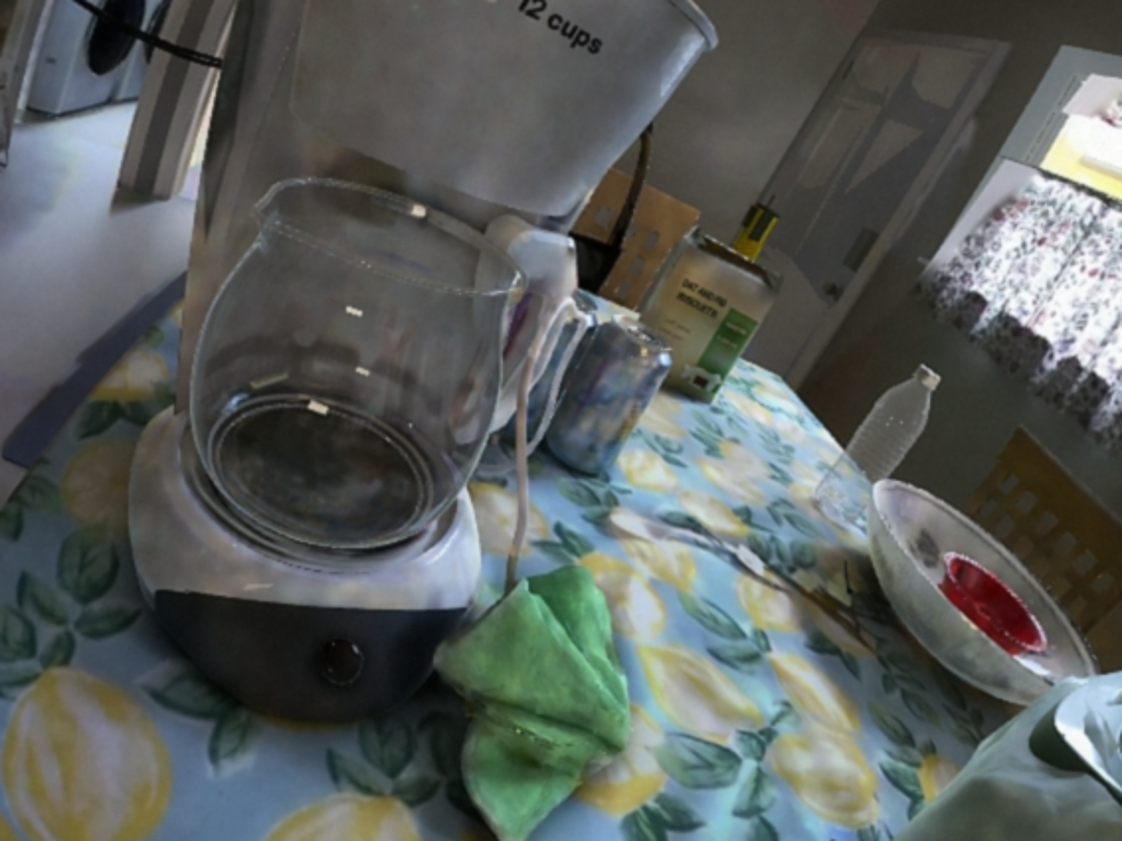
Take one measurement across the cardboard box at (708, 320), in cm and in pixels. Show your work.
Actual span ≈ 13.3 cm
Endpoints: (655, 289), (747, 342)
Span in pixels = √((747 − 655)² + (342 − 289)²) = 106 px
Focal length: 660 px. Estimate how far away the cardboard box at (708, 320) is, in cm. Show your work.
Distance = focal length × actual span ÷ span in pixels = 660 × 13.3 ÷ 106 = 82.8 cm
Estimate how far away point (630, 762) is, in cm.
31.6
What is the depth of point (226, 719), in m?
0.22
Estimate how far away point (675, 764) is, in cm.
33.0
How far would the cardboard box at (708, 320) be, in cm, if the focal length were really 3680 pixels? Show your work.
Distance = focal length × actual span ÷ span in pixels = 3680 × 13.3 ÷ 106 = 461.7 cm
